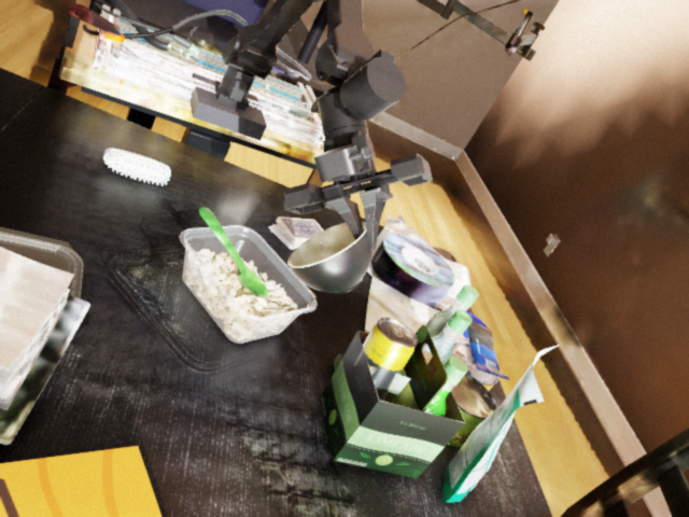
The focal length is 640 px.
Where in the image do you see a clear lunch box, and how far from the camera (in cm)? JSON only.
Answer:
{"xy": [231, 325], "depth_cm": 82.6}

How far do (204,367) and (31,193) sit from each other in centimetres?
36.2

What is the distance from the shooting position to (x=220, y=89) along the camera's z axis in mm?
1259

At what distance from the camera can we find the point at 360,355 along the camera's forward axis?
0.77 metres

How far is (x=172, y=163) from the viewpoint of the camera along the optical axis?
114.9 centimetres

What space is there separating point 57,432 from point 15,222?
1.094ft

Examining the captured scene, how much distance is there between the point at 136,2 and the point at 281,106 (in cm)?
45.7

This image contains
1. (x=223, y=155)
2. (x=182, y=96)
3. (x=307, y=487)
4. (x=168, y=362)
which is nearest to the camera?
(x=307, y=487)

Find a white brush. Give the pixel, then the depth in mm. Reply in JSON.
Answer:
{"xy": [146, 164], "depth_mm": 1041}

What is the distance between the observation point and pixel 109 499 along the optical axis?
0.53m

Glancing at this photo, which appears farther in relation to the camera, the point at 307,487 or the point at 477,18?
the point at 477,18

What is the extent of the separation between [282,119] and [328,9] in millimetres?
461

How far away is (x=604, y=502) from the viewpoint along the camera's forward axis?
1.27 metres

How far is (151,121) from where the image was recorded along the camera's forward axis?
232.6cm

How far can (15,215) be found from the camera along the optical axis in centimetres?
83.9

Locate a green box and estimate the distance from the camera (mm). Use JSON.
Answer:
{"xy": [380, 447], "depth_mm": 755}

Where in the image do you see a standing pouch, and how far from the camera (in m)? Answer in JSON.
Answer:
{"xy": [492, 434], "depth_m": 0.736}

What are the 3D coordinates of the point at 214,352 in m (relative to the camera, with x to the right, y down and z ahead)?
(-0.164, 0.119, 0.811)

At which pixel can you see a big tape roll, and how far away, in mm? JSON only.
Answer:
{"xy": [411, 278], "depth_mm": 1132}

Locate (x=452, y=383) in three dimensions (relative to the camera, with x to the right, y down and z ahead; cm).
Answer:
(12.4, 14.3, 73.5)

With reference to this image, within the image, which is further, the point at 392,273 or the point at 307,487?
the point at 392,273

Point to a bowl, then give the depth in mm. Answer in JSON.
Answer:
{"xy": [336, 246], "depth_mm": 888}

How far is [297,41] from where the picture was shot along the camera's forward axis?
1.95 meters
